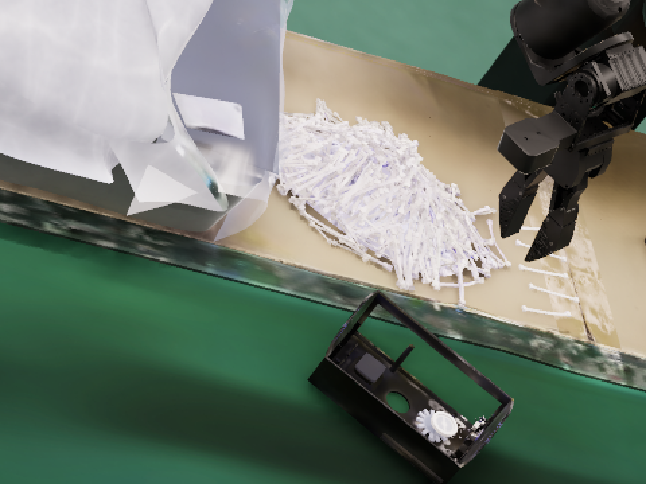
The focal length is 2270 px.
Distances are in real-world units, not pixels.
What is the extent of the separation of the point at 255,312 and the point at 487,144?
52.8cm

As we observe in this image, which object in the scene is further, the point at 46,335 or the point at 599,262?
the point at 599,262

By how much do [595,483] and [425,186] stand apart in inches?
15.62

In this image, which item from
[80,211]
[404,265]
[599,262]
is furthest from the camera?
[599,262]

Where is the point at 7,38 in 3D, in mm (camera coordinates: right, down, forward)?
(-318, -205, 2286)

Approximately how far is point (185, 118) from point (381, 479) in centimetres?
44.0

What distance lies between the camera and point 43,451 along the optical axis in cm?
220.7

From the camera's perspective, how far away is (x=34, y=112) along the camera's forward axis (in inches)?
90.73

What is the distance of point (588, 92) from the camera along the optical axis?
237.1 cm

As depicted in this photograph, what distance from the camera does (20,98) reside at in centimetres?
229.3

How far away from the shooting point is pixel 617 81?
2376mm

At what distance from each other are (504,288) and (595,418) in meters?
0.19

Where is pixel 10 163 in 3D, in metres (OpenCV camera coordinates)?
(-0.330, -0.083, 2.394)

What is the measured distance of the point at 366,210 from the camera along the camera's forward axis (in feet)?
8.61

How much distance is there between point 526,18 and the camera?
242.5 cm

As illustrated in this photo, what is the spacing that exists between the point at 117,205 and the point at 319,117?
305 mm

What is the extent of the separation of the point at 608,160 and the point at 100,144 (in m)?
0.56

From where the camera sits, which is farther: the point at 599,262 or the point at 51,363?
the point at 599,262

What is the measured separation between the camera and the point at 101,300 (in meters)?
2.38

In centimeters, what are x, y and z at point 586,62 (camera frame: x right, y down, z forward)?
(28.2, -19.2, 243.0)

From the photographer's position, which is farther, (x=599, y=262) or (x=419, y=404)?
(x=599, y=262)

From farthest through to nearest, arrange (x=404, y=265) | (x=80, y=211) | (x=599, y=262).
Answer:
(x=599, y=262) → (x=404, y=265) → (x=80, y=211)

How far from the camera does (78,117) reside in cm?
232.5
